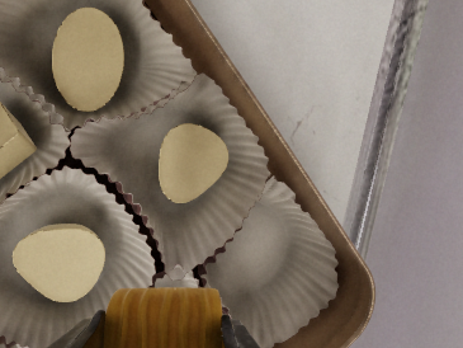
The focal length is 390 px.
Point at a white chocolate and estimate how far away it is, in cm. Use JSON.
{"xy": [95, 41], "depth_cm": 15.7}
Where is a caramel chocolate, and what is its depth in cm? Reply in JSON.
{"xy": [165, 333], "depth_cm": 9.9}
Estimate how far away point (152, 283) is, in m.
0.168
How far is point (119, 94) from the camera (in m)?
0.177
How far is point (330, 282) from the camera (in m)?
0.183
